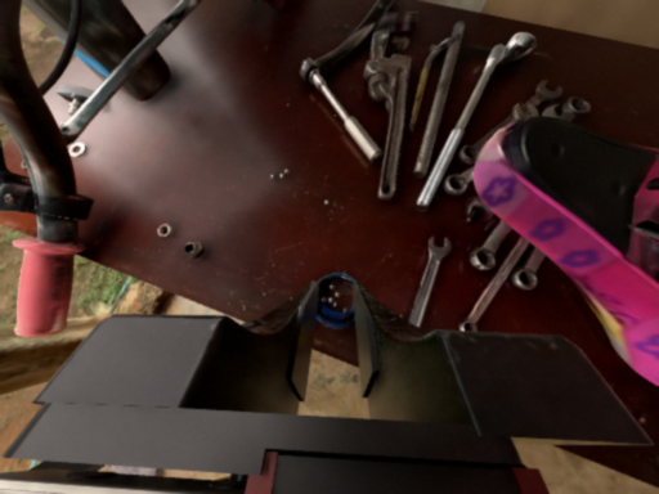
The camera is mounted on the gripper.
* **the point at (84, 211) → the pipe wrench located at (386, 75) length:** 30.8 centimetres
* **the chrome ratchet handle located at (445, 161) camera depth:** 18.9 centimetres
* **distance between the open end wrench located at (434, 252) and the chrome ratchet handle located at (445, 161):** 8.6 centimetres
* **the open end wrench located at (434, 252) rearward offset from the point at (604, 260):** 8.3 centimetres
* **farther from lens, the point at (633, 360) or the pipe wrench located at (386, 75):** The pipe wrench located at (386, 75)
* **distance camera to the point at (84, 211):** 17.9 centimetres
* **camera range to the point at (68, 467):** 28.1 centimetres
